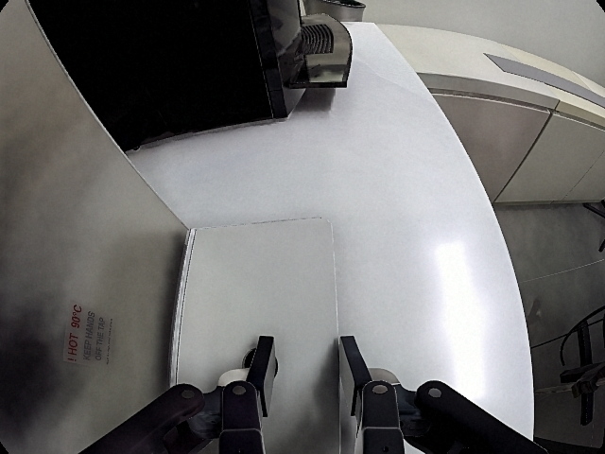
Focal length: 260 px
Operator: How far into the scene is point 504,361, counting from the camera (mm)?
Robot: The camera is 116mm from point 504,361.
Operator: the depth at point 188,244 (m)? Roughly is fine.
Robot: Estimated at 0.16m.
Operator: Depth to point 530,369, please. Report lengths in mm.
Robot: That's 107mm.
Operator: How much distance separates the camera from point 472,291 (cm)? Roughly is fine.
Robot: The camera is 14cm from point 472,291.
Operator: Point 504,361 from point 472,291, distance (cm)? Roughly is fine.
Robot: 6cm
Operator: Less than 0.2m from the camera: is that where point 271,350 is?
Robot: Yes
